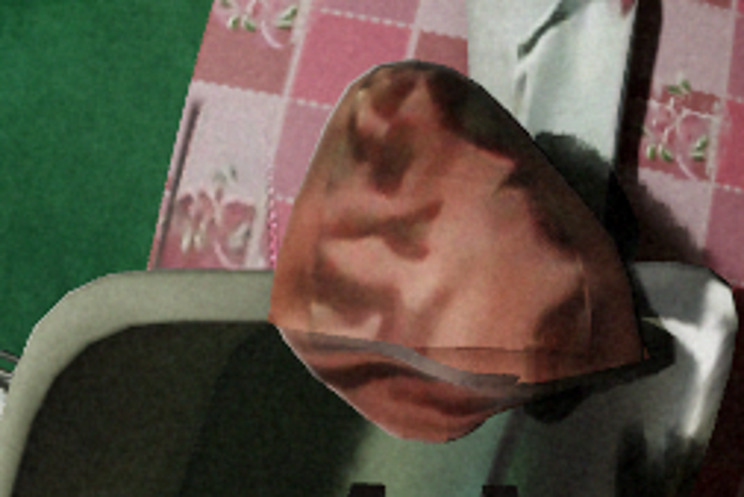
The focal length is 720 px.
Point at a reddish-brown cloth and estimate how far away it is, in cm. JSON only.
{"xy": [513, 289], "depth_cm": 23.4}
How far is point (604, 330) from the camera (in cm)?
23.9
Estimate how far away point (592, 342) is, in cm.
23.7
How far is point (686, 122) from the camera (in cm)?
55.5
